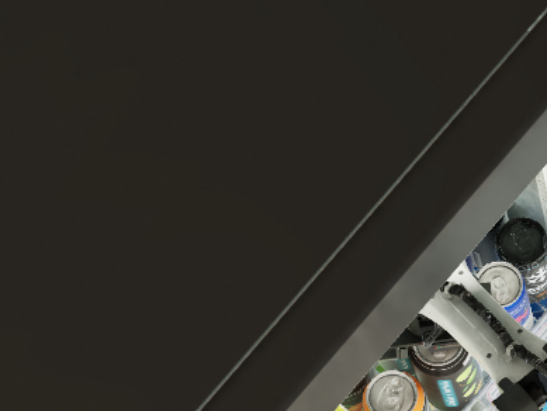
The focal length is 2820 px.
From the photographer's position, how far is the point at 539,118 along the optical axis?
2282mm

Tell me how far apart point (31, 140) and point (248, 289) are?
9.12 inches

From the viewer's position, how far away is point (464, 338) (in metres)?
2.58

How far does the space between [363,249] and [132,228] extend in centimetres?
19.1

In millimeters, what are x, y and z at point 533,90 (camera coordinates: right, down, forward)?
(210, -92, 2283)

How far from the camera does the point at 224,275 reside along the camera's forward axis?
7.447 ft

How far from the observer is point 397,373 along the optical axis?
2908 millimetres

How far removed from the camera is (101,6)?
2375mm

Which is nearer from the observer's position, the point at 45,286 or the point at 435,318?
the point at 45,286

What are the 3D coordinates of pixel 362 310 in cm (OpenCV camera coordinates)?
(7.0, 8.3, 224.1)

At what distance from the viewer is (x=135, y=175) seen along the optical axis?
91.12 inches

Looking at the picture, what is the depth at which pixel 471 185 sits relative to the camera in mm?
2264

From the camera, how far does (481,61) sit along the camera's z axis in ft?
7.55

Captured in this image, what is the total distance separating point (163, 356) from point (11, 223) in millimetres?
178

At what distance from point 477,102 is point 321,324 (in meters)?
0.22

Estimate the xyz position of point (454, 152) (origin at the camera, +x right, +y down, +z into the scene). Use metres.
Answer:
(0.146, -0.042, 2.275)

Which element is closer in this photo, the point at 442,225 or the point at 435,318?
the point at 442,225

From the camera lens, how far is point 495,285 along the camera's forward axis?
294.7 cm

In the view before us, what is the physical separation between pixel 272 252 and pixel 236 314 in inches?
2.30

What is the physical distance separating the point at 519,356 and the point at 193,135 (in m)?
0.40

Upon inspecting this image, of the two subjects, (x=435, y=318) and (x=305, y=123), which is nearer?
(x=305, y=123)
